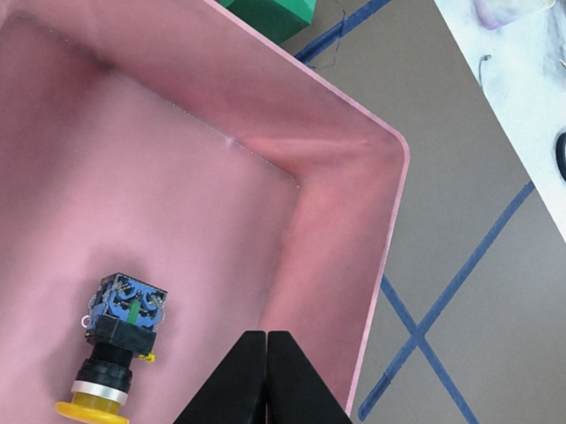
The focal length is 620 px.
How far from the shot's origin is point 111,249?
1.199ft

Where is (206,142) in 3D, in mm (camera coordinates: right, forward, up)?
(-52, 416, 46)

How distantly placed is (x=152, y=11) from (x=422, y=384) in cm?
35.2

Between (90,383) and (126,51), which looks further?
(126,51)

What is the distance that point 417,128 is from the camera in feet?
1.801

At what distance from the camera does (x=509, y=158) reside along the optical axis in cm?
62.2

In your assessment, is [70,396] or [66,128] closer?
[70,396]

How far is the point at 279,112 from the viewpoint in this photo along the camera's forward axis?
0.386 m

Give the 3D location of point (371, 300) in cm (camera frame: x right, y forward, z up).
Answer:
(4.9, 34.7, -4.9)

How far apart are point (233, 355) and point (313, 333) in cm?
27.0

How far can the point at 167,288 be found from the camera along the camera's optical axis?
38.2 centimetres

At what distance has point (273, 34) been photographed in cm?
44.7

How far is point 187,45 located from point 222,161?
94 millimetres

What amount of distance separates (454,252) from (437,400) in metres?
0.128

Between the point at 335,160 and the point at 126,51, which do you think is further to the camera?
the point at 335,160

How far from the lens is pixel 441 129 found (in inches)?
22.38

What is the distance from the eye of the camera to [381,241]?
1.190 ft

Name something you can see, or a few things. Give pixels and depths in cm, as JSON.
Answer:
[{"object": "cup", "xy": [500, 2], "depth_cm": 74.1}]
